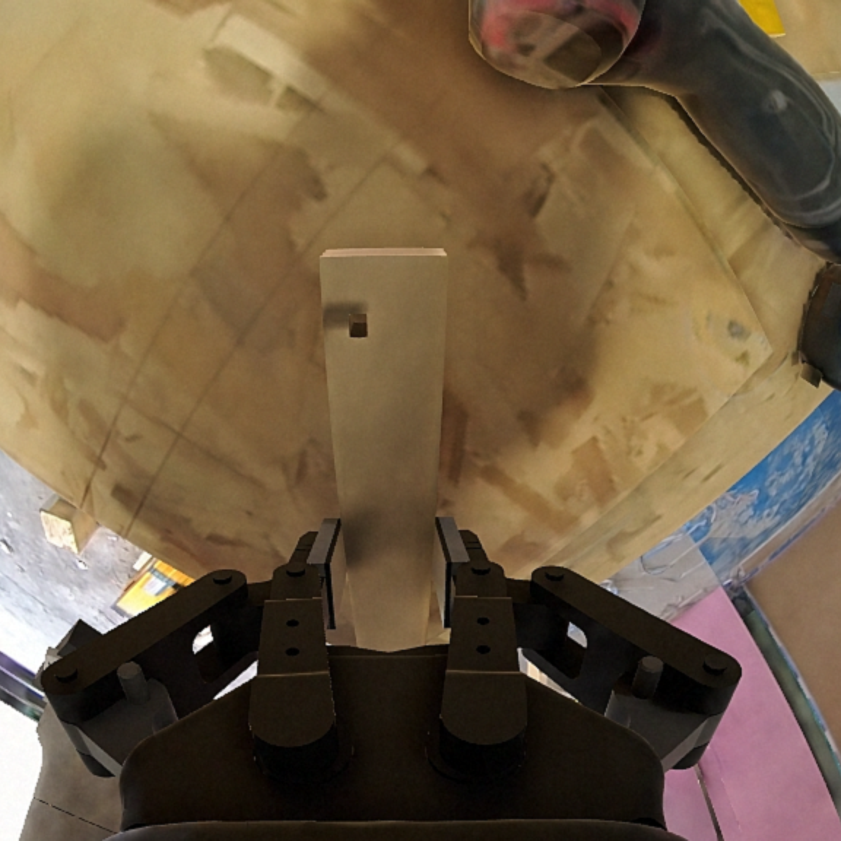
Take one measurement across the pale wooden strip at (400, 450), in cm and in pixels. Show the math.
True size ≈ 3.1 cm
Endpoints: (332, 450), (439, 450)
Apparent size = 439 - 332 = 107 px
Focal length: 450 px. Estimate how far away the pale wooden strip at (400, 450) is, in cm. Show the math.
Distance from the camera = focal length · true size / apparent size = 450 · 3.1 / 107 = 13.0 cm
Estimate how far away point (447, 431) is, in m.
0.19
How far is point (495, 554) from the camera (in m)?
0.23
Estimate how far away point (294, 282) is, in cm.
15.9
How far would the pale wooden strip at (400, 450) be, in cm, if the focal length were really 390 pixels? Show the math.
Distance from the camera = focal length · true size / apparent size = 390 · 3.1 / 107 = 11.3 cm
